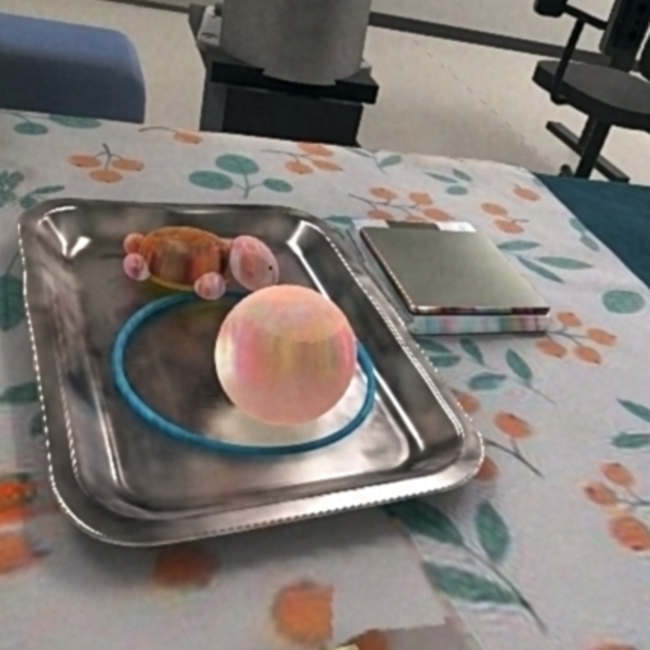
* **3D dist the pink orange ball near (274, 337) to the toy turtle near (259, 269) (cm):** 10.7
* **the toy turtle near (259, 269) compared to the blue ring near (345, 430), nearer:** blue ring
* **more remote of the pink orange ball near (274, 337) and the scale near (446, 290):** scale
